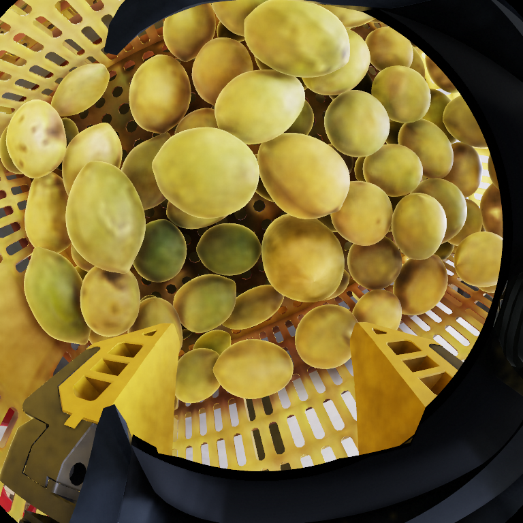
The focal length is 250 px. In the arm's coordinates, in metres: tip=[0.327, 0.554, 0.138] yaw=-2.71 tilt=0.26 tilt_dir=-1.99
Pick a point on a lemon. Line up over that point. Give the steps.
Lemon: pixel (316, 50)
Going straight down, the gripper lands at: (238, 252)
Offset right in the picture ≈ 0.032 m
Offset up in the picture ≈ 0.127 m
Picture right, in the arm's axes = (cos(yaw), sin(yaw)) = (cos(-2.71), sin(-2.71)) = (-0.908, -0.418)
Picture up, in the arm's axes = (-sin(yaw), cos(yaw)) = (0.418, -0.908)
Move = offset right × picture right + offset up × picture up = 0.032 × (-0.908, -0.418) + 0.127 × (0.418, -0.908) = (0.024, -0.129) m
Target = tip + move = (0.327, 0.554) + (0.024, -0.129) = (0.351, 0.425) m
Distance to move = √(0.024² + (-0.129)²) = 0.131 m
Lined up already (within 0.02 m)? 0.131 ≥ 0.02, so no
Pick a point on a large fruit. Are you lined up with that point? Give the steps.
Large fruit: pixel (319, 263)
Going straight down, the gripper lands at: (238, 252)
Offset right in the picture ≈ 0.053 m
Offset up in the picture ≈ 0.001 m
Picture right, in the arm's axes = (cos(yaw), sin(yaw)) = (cos(-2.71), sin(-2.71)) = (-0.908, -0.418)
Picture up, in the arm's axes = (-sin(yaw), cos(yaw)) = (0.418, -0.908)
Move = offset right × picture right + offset up × picture up = 0.053 × (-0.908, -0.418) + 0.001 × (0.418, -0.908) = (-0.048, -0.023) m
Target = tip + move = (0.327, 0.554) + (-0.048, -0.023) = (0.279, 0.531) m
Distance to move = √((-0.048)² + (-0.023)²) = 0.053 m
Lined up (within 0.02 m)? 0.053 ≥ 0.02, so no
